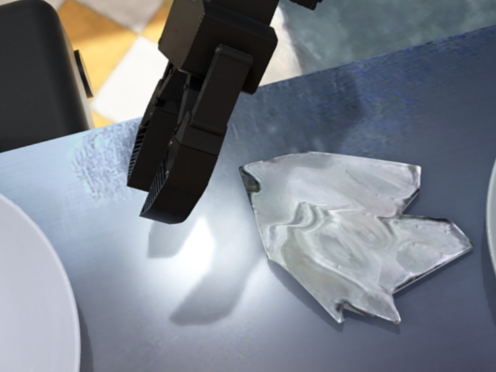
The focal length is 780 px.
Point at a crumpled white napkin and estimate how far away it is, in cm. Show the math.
Position in the image: (350, 266)
Edge pixels: (285, 155), (414, 281)
Apparent size = sqrt((414 - 285)**2 + (281 - 155)**2) = 180 px
Real size ~ 15.2 cm
Depth = focal length * real size / apparent size = 780 * 15.2 / 180 = 65.9 cm
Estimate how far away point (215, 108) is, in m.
0.491
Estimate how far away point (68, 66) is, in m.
1.397
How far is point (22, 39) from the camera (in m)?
1.385
